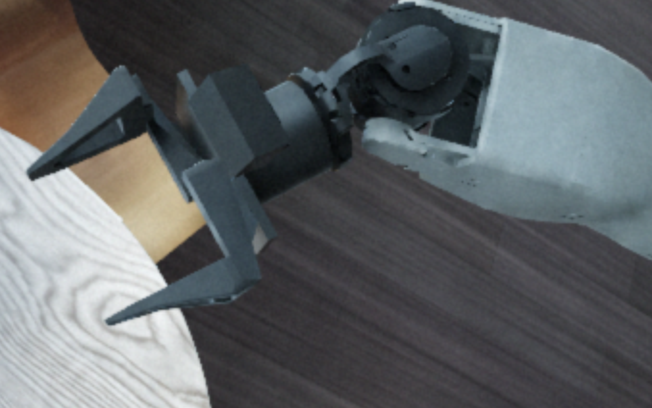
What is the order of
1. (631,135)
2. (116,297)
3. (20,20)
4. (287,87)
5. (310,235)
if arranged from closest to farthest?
(287,87) < (631,135) < (116,297) < (20,20) < (310,235)

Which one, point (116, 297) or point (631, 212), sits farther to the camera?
point (116, 297)

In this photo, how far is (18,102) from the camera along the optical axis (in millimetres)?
1057

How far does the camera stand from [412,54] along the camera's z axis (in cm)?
42.6

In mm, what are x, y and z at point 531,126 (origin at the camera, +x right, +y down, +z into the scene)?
(117, -43, 447)

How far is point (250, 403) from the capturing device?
1.738m

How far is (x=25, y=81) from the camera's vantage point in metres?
1.067

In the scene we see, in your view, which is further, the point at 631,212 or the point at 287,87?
the point at 631,212

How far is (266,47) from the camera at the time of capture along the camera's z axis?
2.116m

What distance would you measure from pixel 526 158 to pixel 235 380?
1410 mm

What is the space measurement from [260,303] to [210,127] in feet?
5.007

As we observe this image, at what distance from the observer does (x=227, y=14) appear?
6.866 ft

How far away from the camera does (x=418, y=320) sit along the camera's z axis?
2044mm

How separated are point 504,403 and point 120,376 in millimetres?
1693

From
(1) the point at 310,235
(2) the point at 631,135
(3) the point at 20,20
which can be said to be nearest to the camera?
(2) the point at 631,135

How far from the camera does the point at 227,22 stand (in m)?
2.084

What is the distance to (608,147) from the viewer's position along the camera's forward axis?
18.09 inches

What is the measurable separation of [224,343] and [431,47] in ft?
4.677

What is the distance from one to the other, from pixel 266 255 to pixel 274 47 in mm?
610

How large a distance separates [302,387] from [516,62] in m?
1.472

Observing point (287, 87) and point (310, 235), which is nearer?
point (287, 87)

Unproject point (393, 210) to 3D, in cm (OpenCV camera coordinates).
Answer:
(18.6, 2.2, 213.1)

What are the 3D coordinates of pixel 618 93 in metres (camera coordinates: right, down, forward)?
(0.171, -0.064, 0.468)
